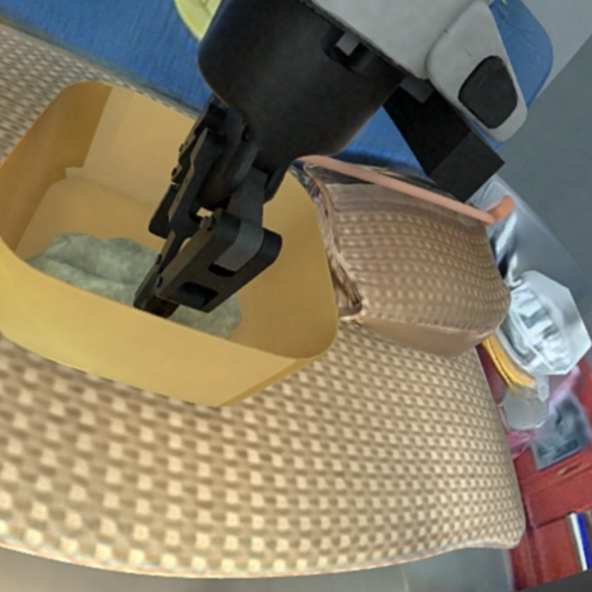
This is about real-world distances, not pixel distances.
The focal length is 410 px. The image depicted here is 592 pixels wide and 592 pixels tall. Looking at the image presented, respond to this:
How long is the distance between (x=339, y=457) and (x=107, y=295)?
0.203 meters

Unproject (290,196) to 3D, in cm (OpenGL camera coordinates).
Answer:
(-0.4, 7.8, -32.0)

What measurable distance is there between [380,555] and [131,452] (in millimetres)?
202

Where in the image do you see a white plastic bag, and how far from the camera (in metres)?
(541, 343), 0.798 metres

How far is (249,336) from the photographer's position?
30.4 centimetres

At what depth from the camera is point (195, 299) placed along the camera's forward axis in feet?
0.554

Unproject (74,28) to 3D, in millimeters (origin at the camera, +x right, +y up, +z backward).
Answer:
(-249, 303, -352)

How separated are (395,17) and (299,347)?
0.195 m

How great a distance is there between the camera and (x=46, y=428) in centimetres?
18.1

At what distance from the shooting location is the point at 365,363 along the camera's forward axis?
15.20 inches

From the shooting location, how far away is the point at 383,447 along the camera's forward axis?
334mm

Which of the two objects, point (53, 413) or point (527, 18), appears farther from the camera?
point (527, 18)

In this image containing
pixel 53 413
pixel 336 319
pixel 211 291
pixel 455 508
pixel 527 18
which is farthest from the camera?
pixel 527 18

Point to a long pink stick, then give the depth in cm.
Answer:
(501,206), 44.7 cm

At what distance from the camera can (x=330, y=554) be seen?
247 mm

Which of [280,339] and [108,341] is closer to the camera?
[108,341]

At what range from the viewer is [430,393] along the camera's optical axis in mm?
414

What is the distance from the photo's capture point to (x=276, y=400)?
0.296 metres

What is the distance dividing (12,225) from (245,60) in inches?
7.22
